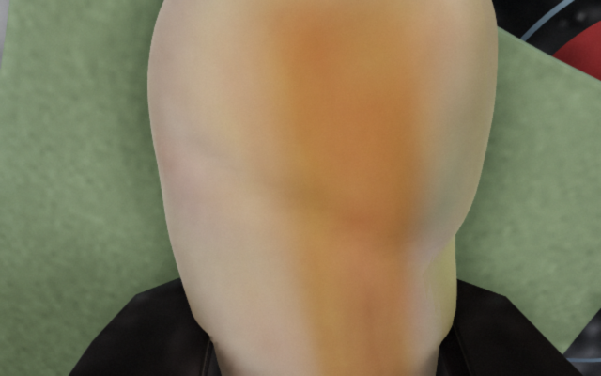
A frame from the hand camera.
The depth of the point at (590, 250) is ninety millimetres.
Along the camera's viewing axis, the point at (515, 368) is fifty-seven millimetres out.
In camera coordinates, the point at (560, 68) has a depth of seventy-six millimetres.
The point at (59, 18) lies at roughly seventy-six millimetres from the camera.
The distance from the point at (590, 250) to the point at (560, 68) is thirty-three millimetres.
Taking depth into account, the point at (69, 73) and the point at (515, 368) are seventy-two millimetres apart.
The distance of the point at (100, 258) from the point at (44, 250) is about ten millimetres.
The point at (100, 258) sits ninety-two millimetres from the camera.
